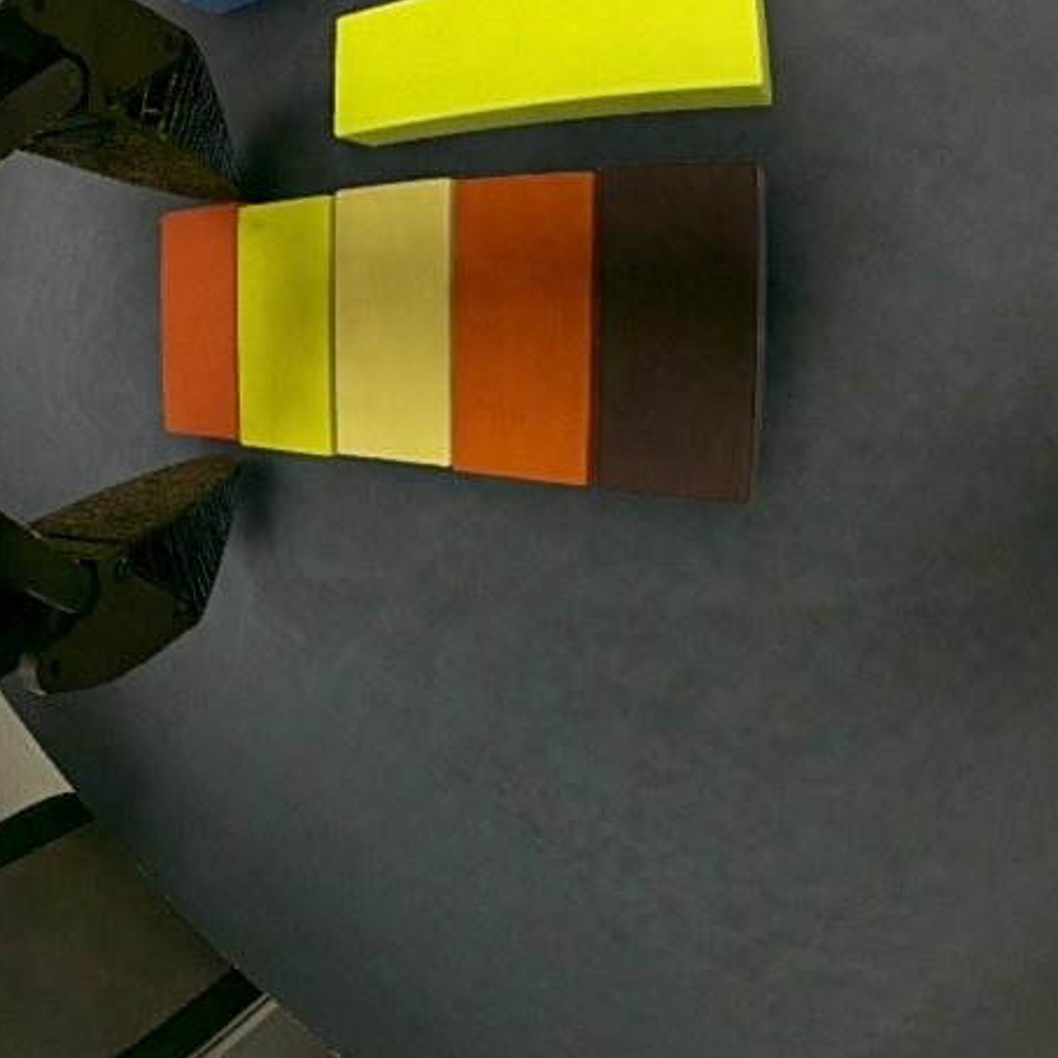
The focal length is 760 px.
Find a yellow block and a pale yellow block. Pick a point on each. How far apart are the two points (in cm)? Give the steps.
Yellow block: at (283, 231), depth ≈ 16.5 cm
Pale yellow block: at (390, 336), depth ≈ 15.5 cm
Offset across the image ≈ 3.7 cm
Depth offset = 16.5 − 15.5 = 1.0 cm
Straight-line distance = √(offset across the image² + depth offset²) = √(3.7² + 1.0²) = 3.8 cm
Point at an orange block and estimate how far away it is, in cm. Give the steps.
Location: (511, 322)
Edges: (525, 175), (525, 477)
Apparent span = 477 − 175 = 302 px
Actual span ≈ 5.7 cm
Depth = focal length × actual span / apparent span = 760 × 5.7 / 302 = 14.3 cm
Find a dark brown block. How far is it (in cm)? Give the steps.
Location: (667, 327)
Edges: (680, 498), (683, 163)
Apparent span = √((683 − 680)² + (498 − 163)²) = 335 px
Actual span ≈ 5.8 cm
Depth = focal length × actual span / apparent span = 760 × 5.8 / 335 = 13.2 cm
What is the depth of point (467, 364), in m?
0.15
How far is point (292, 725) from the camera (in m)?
0.20
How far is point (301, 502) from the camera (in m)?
0.19
